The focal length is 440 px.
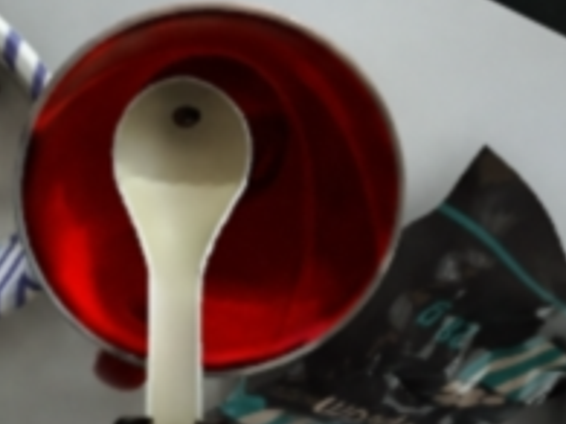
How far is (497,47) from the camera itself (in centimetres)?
21.0

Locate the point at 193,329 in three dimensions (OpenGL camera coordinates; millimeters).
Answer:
(-21, -24, -94)

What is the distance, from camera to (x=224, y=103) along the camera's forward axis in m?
0.12

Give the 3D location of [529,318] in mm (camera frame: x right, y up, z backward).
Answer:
(94, -41, -212)

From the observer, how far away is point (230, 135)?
0.12 m

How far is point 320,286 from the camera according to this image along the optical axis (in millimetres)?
126

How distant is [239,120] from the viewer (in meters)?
0.12

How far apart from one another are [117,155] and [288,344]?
6.6 cm

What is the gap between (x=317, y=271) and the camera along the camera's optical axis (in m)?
0.13

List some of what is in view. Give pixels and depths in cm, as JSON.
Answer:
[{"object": "cream spoon", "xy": [178, 178], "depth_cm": 11.7}]

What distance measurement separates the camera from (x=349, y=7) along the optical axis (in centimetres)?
19.2

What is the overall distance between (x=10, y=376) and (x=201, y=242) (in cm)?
19.4

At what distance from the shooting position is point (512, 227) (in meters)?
0.20

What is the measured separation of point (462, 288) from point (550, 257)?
0.124 feet
